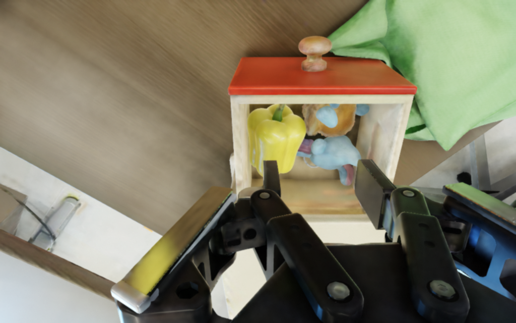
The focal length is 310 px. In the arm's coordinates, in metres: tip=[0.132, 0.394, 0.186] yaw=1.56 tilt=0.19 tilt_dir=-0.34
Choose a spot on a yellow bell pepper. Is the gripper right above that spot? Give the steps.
Yellow bell pepper: pixel (274, 138)
Going straight down, the gripper lands at: (302, 94)
Offset right in the picture ≈ -0.024 m
Offset up in the picture ≈ -0.017 m
Picture right, in the arm's axes = (cos(yaw), sin(yaw)) = (cos(1.56), sin(1.56)) = (0.011, 1.000)
Picture up, in the arm's axes = (-sin(yaw), cos(yaw)) = (-1.000, 0.011)
Move = offset right × picture right + offset up × picture up = -0.024 × (0.011, 1.000) + (-0.017) × (-1.000, 0.011) = (0.017, -0.024) m
Goal = tip + move = (0.132, 0.394) + (0.017, -0.024) = (0.149, 0.370) m
Distance to move = √(0.017² + (-0.024)²) = 0.029 m
Lined up (within 0.02 m)? 0.029 ≥ 0.02, so no
